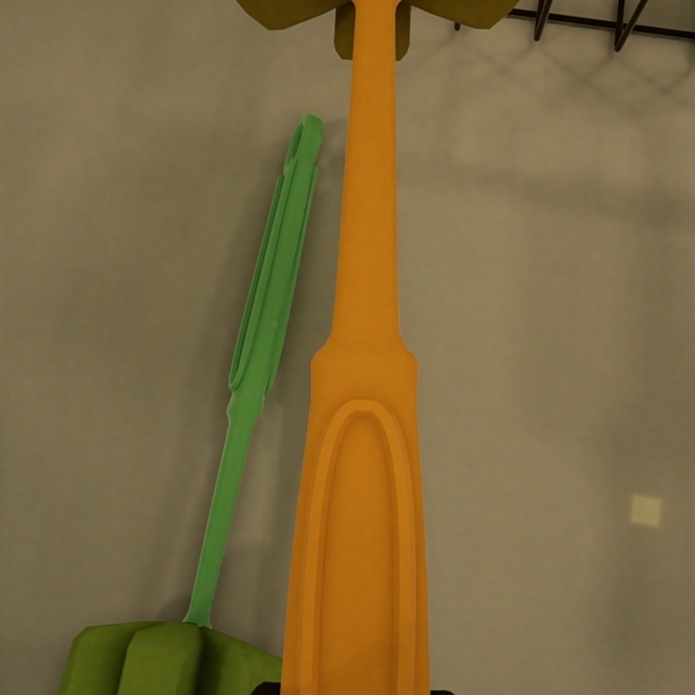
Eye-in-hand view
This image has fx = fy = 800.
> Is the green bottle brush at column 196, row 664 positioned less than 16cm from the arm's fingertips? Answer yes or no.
yes
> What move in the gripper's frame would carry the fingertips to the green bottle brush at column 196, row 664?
3.7cm to the left, 4.6cm down, 5.7cm forward
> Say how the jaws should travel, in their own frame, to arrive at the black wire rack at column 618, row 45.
8.1cm to the right, 7.9cm up, 21.9cm forward
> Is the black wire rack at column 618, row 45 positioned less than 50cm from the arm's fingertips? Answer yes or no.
yes
